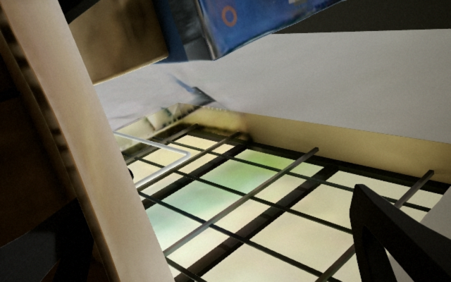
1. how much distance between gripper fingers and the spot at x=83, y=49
I estimate 402 millimetres.
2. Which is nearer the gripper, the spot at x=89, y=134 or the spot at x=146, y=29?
The spot at x=89, y=134 is nearer.
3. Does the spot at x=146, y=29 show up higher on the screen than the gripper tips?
Yes.
